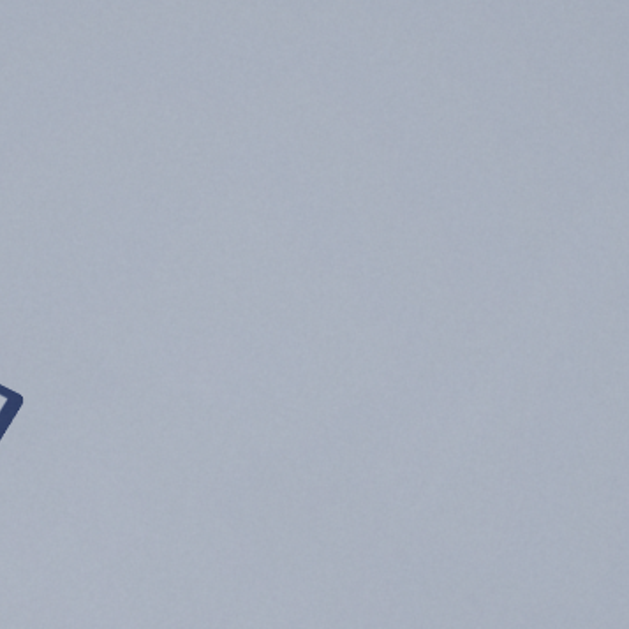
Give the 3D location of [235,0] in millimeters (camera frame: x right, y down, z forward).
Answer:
(-8, -32, 526)

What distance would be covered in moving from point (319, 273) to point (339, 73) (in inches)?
0.87

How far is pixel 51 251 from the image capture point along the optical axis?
0.52 meters

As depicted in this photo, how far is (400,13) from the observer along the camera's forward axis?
0.53 m

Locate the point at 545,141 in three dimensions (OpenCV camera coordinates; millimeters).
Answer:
(23, -17, 521)

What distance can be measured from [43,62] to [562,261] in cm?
5.6

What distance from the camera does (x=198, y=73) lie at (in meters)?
0.52

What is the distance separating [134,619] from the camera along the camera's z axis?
1.643 ft

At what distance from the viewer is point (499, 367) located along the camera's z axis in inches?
20.14

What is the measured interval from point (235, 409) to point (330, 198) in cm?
2.5

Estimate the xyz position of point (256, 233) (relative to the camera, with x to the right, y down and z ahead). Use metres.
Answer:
(-0.006, -0.008, 0.516)

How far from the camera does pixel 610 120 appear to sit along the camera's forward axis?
1.712 ft

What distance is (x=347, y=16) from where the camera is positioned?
0.53 m

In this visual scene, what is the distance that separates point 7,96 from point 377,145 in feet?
0.12

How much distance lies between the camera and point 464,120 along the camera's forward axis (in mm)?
521

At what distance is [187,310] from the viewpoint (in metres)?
0.51
